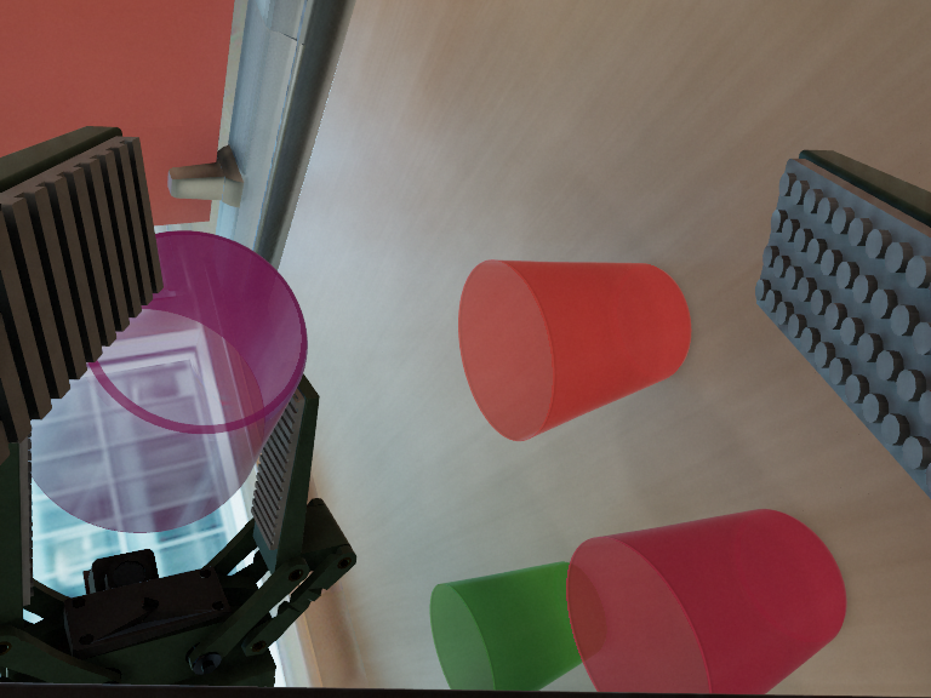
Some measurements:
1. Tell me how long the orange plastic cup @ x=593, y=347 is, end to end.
about 10.3 centimetres
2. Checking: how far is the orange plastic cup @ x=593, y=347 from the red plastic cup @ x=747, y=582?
about 10.0 centimetres
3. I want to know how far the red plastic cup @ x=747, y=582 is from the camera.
about 25.5 centimetres
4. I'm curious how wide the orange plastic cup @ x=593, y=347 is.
about 6.6 centimetres
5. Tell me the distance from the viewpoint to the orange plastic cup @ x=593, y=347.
about 29.2 centimetres
